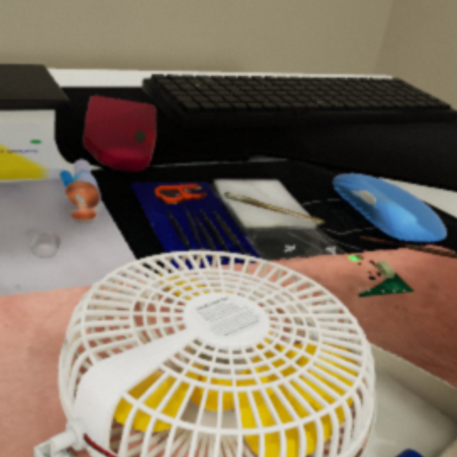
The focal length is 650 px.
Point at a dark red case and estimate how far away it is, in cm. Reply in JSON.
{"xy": [125, 149], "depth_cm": 59.7}
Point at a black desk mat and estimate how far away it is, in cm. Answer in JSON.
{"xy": [417, 149], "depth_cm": 76.9}
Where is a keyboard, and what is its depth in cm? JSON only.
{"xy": [363, 95], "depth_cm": 85.1}
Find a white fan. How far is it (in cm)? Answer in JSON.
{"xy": [194, 397], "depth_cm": 33.4}
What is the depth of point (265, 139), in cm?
71.7
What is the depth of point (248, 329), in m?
0.32
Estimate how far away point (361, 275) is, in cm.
49.2
